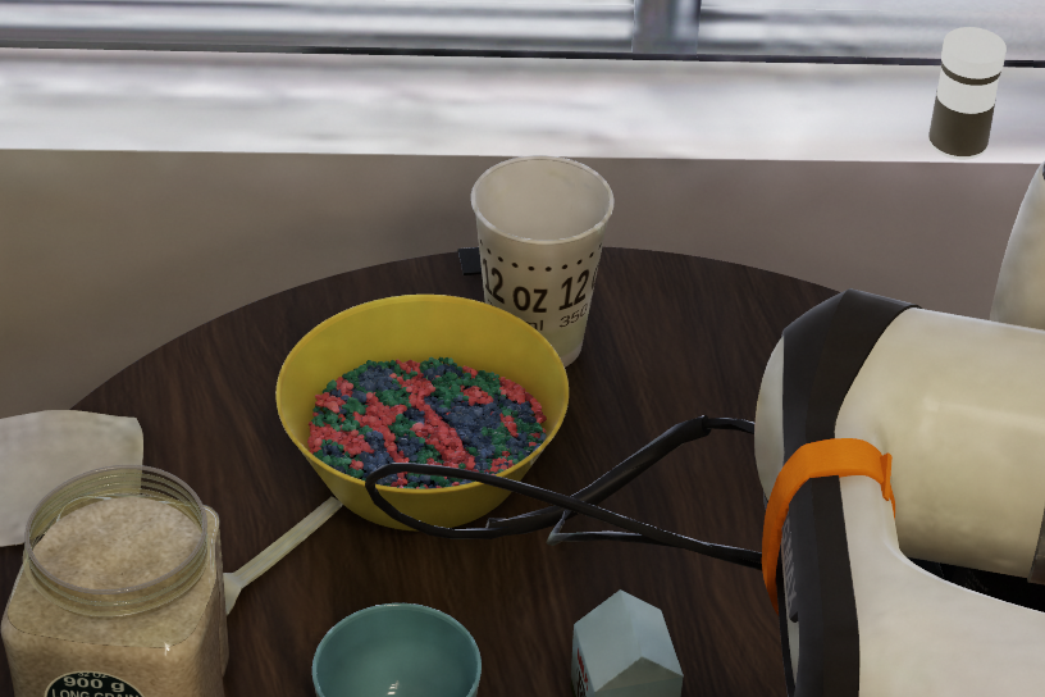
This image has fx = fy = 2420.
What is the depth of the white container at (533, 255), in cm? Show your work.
True size ≈ 7.8 cm
Edges: (479, 243), (597, 270)
Size in the image = sqrt((597 - 479)^2 + (270 - 243)^2) = 121 px
Depth = focal length * true size / size in the image = 2420 * 7.8 / 121 = 156.0 cm
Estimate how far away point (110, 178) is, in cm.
206.6
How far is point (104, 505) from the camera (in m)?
1.299
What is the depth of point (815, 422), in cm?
88.0
